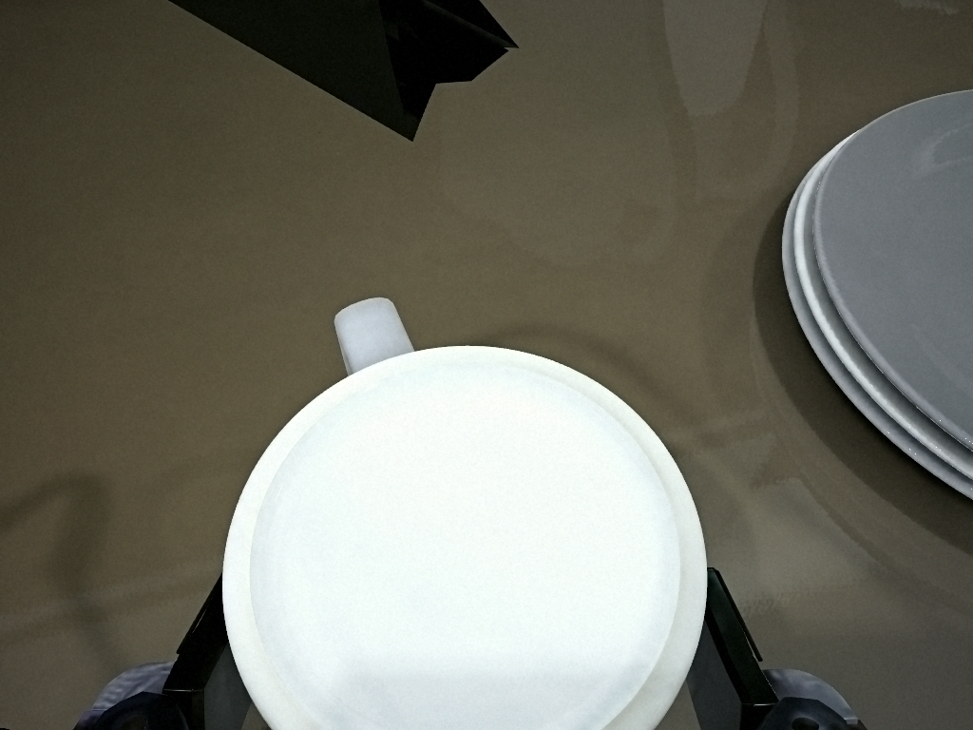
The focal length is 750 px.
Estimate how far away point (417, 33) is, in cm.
1.7
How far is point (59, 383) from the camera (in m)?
0.260
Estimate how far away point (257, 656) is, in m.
0.115
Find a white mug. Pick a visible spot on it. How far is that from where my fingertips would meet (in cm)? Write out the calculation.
Where the fingertips would meet: at (475, 565), depth ~ 16.9 cm
White mug: at (389, 500), depth ~ 13.3 cm
Forward = object depth - fingertip depth = 13.3 - 16.9 = -3.6 cm
Right of the fingertips ~ -1.5 cm
Down from the fingertips ~ -2.1 cm
Distance = sqrt(forward**2 + right**2 + down**2) = sqrt((-3.6)**2 + (-1.5)**2 + (-2.1)**2) = 4.4 cm
